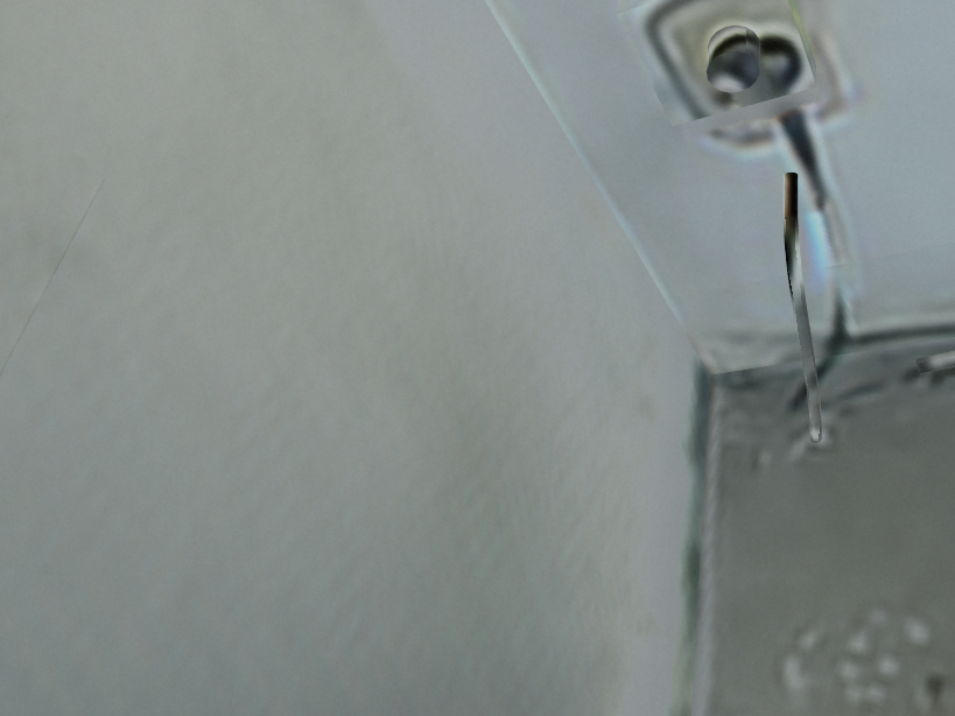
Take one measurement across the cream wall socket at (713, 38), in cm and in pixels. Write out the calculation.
Actual span ≈ 8.2 cm
Edges: (641, 63), (798, 10)
Apparent span = √((798 - 641)² + (63 - 10)²) = 166 px
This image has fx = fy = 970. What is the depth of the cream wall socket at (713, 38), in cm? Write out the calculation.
Depth = focal length × actual span / apparent span = 970 × 8.2 / 166 = 47.9 cm
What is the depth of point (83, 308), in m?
0.269
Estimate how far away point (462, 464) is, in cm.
42.8
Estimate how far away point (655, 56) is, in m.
0.507
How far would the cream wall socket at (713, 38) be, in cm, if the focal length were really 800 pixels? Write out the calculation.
Depth = focal length × actual span / apparent span = 800 × 8.2 / 166 = 39.5 cm
